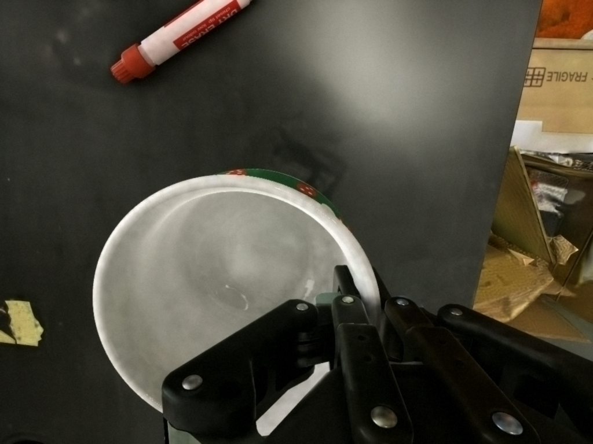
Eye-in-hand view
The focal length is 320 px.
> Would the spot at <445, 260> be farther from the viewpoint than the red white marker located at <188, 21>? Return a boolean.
true
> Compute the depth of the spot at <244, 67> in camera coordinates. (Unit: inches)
9.5 inches
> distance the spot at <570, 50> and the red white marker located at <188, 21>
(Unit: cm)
83.0 centimeters
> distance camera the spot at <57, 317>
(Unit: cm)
30.4 centimeters
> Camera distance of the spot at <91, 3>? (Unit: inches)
9.3 inches
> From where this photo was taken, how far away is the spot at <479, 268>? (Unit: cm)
27.4 centimeters
